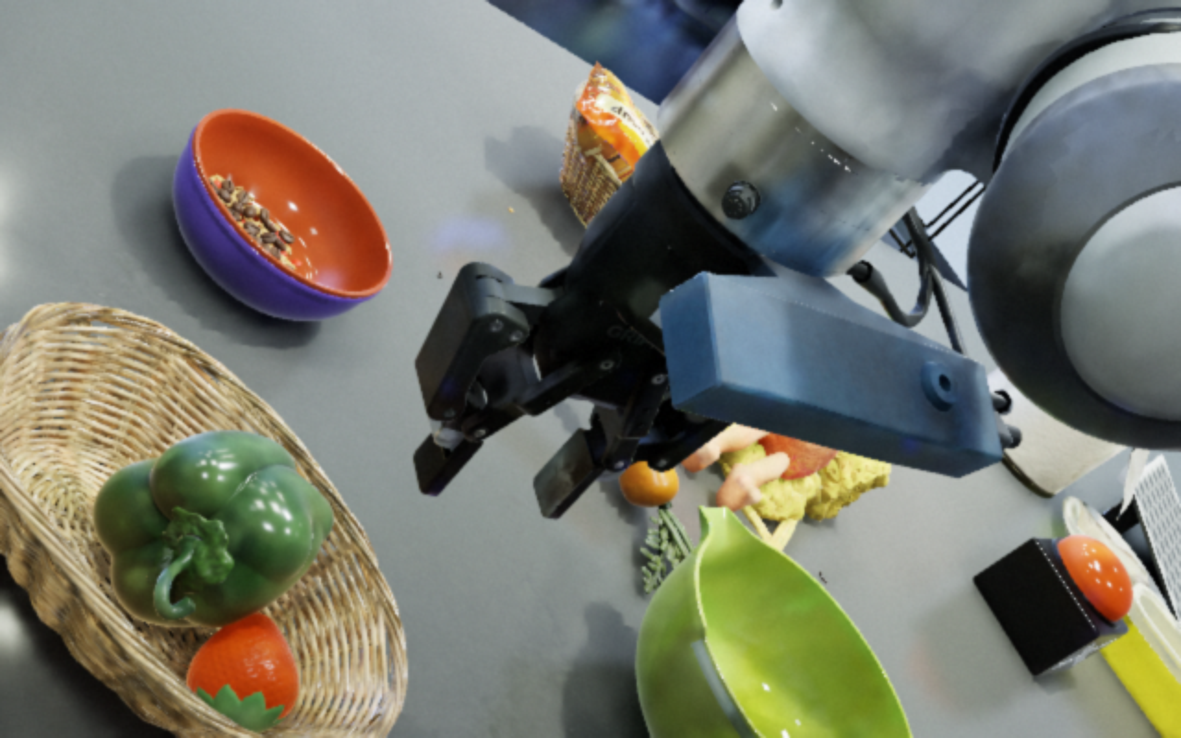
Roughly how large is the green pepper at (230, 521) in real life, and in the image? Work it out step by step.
True size ~ 8.7 cm
Endpoints: (110, 576), (311, 484)
Size in pixels = sqrt((311 - 110)**2 + (576 - 484)**2) = 221 px
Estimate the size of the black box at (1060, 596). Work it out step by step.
True size ~ 12.6 cm
Endpoints: (1004, 632), (1120, 560)
Size in pixels = sqrt((1120 - 1004)**2 + (632 - 560)**2) = 137 px
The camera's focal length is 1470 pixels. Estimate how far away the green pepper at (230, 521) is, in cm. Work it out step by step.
Depth = focal length * true size / size in pixels = 1470 * 8.7 / 221 = 57.9 cm
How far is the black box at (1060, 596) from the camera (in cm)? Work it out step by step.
Depth = focal length * true size / size in pixels = 1470 * 12.6 / 137 = 135.2 cm
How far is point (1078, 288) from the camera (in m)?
0.361
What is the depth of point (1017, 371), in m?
0.394
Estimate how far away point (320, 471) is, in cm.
66.5
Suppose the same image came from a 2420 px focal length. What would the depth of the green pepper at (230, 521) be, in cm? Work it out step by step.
Depth = focal length * true size / size in pixels = 2420 * 8.7 / 221 = 95.3 cm
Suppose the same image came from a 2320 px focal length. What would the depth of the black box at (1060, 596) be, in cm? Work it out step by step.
Depth = focal length * true size / size in pixels = 2320 * 12.6 / 137 = 213.4 cm
